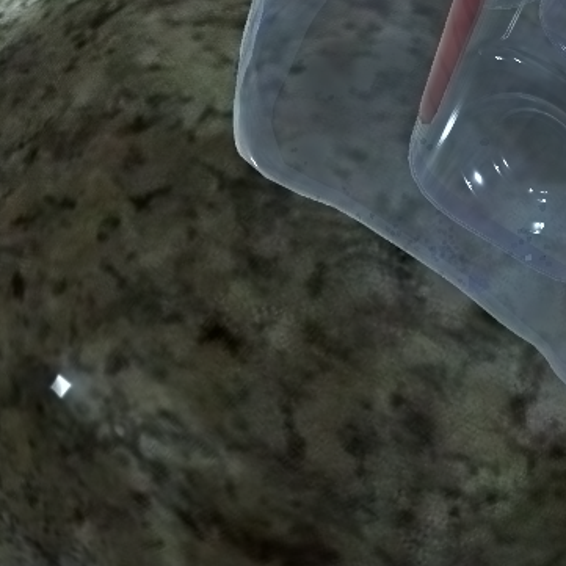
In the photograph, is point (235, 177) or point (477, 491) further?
point (235, 177)

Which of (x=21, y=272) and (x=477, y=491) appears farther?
(x=21, y=272)

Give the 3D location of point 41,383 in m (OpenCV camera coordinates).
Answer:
(-0.068, 0.024, 0.111)

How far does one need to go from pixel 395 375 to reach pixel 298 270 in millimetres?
34

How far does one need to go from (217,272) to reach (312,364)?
0.106 feet

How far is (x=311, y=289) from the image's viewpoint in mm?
106

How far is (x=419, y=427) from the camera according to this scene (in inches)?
3.83

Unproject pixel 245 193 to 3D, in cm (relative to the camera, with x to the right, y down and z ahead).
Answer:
(-1.0, -2.3, 11.2)

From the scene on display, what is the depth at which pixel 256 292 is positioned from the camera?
4.22 inches

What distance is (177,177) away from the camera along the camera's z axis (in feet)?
0.378

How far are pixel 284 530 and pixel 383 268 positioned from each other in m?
0.068

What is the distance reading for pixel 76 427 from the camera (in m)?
0.108

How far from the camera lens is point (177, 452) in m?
0.103

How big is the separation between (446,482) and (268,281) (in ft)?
0.213

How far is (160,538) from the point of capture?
3.94 inches

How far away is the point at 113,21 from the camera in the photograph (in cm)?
13.0

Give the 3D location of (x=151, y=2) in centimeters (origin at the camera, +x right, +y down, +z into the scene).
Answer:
(-4.6, -9.7, 12.9)

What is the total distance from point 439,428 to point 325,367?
3.1cm

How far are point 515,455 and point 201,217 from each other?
0.099 m

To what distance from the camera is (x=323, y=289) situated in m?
0.105
